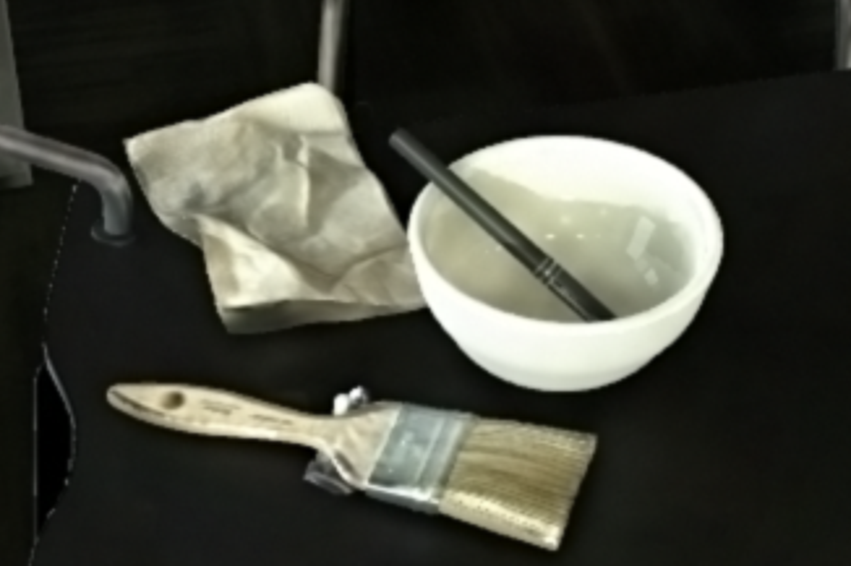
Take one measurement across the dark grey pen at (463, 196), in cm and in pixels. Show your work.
Physical size: about 8.4 cm
Edge pixels: (394, 134), (538, 263)
Size in the image = sqrt((538 - 394)^2 + (263 - 134)^2) = 193 px
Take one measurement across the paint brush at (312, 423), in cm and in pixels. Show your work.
Physical size: about 19.1 cm
Edge pixels: (157, 383), (576, 493)
Size in the image = sqrt((576 - 157)^2 + (493 - 383)^2) = 433 px
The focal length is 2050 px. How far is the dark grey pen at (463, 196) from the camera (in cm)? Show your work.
Distance = focal length * physical size / size in the image = 2050 * 8.4 / 193 = 89.2 cm
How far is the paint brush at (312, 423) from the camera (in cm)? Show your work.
Distance = focal length * physical size / size in the image = 2050 * 19.1 / 433 = 90.4 cm
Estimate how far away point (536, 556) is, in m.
0.836
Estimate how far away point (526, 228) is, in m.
0.939
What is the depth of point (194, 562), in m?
0.840
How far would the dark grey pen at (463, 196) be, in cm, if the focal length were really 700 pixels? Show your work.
Distance = focal length * physical size / size in the image = 700 * 8.4 / 193 = 30.5 cm
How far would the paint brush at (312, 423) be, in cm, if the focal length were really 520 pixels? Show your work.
Distance = focal length * physical size / size in the image = 520 * 19.1 / 433 = 22.9 cm
